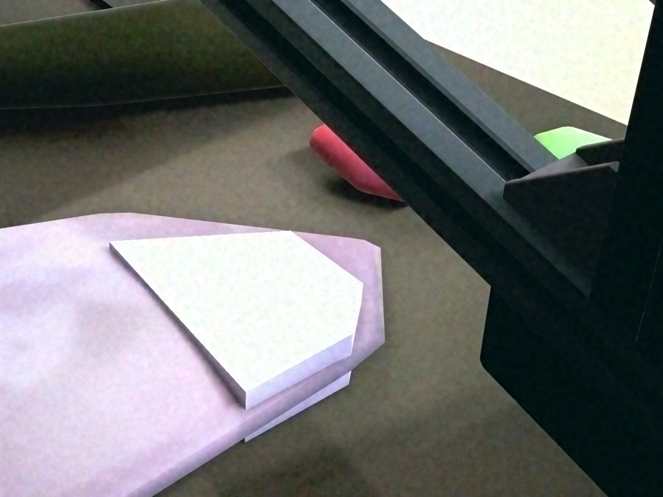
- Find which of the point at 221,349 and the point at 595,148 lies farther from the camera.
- The point at 221,349
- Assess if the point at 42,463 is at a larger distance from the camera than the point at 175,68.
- No
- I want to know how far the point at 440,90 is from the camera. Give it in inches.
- 15 inches
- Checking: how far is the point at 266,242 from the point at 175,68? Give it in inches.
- 4 inches
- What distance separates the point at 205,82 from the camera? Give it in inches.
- 26 inches
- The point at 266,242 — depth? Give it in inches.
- 24 inches
